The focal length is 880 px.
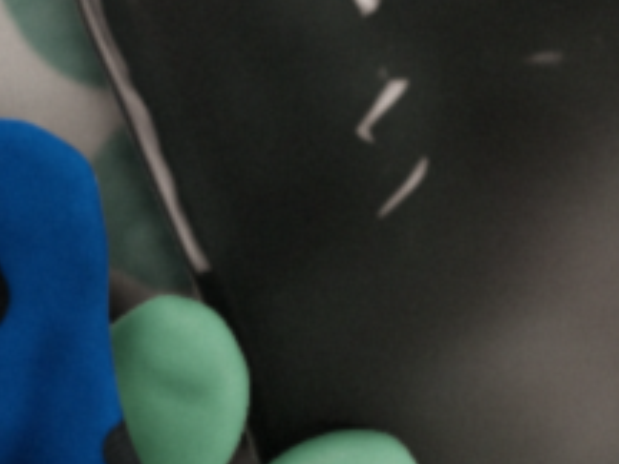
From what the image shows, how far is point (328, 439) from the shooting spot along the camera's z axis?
0.14 meters

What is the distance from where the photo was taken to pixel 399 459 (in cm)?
13.8

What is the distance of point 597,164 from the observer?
0.15 meters

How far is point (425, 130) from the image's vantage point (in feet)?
0.47

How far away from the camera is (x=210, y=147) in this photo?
0.14 metres

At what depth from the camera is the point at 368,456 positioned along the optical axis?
0.14m

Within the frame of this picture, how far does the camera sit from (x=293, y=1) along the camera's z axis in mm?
140

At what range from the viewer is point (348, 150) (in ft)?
0.47
